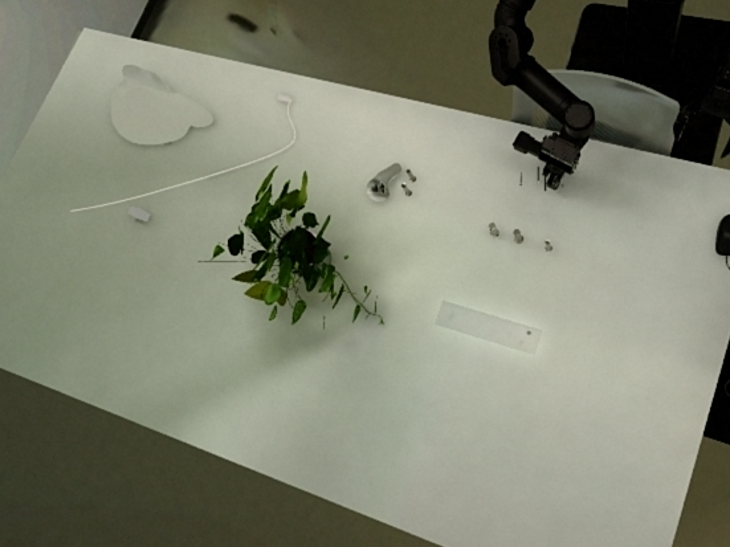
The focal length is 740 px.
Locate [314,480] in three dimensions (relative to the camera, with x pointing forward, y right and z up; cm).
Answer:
(207.5, -13.9, -57.4)

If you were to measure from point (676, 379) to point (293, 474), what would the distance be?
3.507 ft

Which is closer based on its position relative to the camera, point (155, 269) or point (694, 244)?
point (694, 244)

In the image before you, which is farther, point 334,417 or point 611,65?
point 611,65

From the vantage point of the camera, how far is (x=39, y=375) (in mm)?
2411

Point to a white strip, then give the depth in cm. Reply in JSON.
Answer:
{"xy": [469, 319], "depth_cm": 205.9}

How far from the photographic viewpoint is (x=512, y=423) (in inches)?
77.17

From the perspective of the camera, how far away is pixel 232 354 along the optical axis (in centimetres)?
224.2

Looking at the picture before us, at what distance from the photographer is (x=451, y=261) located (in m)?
2.121

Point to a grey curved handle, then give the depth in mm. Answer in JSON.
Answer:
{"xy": [383, 178], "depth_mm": 2197}

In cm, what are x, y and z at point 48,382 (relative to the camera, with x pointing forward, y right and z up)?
(239.5, -98.5, -34.0)

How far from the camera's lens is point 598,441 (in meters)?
1.886

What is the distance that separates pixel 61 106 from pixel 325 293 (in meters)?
1.209

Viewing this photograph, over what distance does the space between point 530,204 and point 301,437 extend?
92.7cm

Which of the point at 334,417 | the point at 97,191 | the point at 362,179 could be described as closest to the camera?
the point at 334,417

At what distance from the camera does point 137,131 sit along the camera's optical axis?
248.5 cm

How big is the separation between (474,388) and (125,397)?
1067 mm

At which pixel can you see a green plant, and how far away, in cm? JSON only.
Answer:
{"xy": [294, 258], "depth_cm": 212.2}

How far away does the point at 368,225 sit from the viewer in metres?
2.221

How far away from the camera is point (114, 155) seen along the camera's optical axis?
254.3 centimetres
